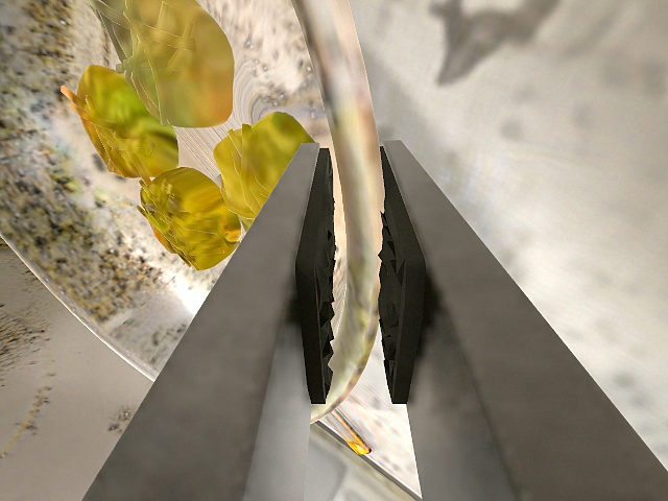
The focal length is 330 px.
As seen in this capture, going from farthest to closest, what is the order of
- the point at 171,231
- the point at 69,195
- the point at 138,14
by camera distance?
1. the point at 69,195
2. the point at 171,231
3. the point at 138,14

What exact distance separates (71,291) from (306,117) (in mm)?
159

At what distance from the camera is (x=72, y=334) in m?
0.28

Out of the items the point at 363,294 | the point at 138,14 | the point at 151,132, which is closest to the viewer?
the point at 363,294

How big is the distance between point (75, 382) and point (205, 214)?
0.22m

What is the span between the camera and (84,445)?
0.776ft

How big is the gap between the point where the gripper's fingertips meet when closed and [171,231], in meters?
0.12

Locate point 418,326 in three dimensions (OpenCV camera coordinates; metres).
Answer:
(0.009, 0.008, 0.036)

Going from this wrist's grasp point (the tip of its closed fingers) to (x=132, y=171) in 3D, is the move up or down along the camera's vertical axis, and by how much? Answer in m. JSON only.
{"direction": "up", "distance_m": 0.024}

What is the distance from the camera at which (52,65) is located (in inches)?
6.27

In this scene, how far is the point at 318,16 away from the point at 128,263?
0.19 meters

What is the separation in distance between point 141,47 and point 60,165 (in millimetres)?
108

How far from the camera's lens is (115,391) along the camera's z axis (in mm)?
265

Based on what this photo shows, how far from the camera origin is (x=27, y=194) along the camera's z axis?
0.17m

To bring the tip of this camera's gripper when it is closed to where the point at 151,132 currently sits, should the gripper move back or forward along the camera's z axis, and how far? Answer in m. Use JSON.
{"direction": "forward", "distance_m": 0.058}

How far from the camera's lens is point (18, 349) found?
0.853 ft

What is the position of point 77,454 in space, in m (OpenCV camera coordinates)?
(-0.179, 0.142, 0.232)

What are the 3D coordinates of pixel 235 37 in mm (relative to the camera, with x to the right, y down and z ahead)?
(-34, -73, 114)

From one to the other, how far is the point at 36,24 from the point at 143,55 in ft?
0.27

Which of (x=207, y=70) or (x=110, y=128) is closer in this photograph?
(x=207, y=70)

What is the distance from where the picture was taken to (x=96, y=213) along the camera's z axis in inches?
7.45

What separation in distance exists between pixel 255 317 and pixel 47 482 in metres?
0.30

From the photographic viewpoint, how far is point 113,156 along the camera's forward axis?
0.491 feet

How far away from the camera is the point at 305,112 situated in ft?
0.38

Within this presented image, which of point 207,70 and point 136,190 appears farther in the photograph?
point 136,190

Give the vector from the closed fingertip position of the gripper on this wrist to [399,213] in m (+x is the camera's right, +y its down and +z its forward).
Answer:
(0.004, 0.007, -0.034)

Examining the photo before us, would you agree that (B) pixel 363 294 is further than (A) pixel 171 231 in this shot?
No
